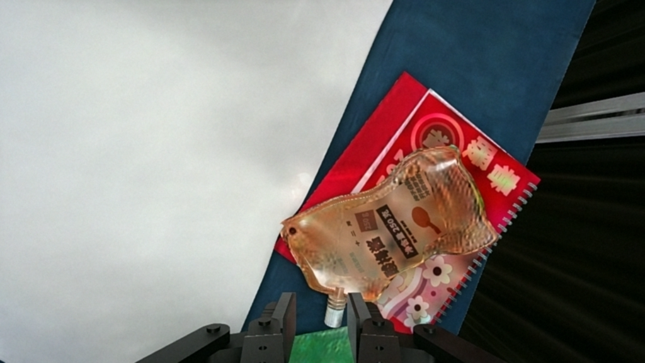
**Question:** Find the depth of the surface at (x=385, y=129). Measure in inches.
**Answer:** 12.0 in

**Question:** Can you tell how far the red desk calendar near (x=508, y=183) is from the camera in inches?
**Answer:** 12.4 in

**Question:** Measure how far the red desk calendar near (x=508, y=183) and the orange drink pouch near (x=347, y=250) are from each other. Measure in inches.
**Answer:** 6.7 in

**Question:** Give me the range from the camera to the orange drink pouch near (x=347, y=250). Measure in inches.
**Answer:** 11.6 in

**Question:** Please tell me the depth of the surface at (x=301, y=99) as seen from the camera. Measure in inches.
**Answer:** 11.7 in

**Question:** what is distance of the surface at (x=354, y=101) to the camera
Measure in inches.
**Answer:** 12.2 in

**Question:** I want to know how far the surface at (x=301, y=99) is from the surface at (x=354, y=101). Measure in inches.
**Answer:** 2.0 in

